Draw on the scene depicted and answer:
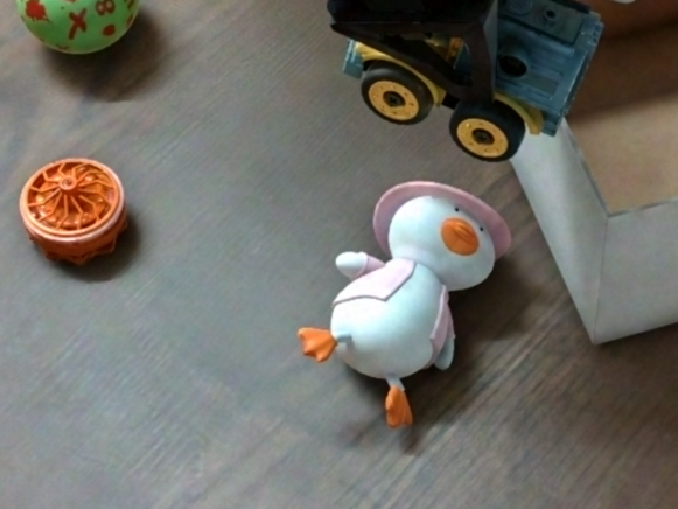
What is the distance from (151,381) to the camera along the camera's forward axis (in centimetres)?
102.2

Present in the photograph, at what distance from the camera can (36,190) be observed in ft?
3.469

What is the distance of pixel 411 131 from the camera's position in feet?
3.629

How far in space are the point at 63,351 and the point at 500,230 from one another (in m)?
0.219

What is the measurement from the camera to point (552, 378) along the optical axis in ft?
3.332

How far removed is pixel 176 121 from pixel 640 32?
0.825 ft

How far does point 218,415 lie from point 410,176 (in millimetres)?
169

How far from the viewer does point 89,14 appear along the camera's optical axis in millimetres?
1099

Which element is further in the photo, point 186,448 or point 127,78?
point 127,78

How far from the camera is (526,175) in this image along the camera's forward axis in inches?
41.97

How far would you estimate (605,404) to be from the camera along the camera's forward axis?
100.6 cm

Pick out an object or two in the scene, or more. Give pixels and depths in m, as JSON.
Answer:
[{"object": "white duck toy", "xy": [398, 322], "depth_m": 0.982}, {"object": "round orange toy", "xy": [77, 195], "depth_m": 1.049}]

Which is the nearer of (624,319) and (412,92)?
(412,92)

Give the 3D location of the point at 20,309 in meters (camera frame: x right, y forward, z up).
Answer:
(-0.157, 1.048, -0.027)

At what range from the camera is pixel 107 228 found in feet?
3.444

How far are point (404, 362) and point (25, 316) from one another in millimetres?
194

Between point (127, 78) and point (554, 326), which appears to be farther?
point (127, 78)

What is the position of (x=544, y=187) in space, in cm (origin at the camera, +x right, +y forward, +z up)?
(10.0, 103.7, 3.3)
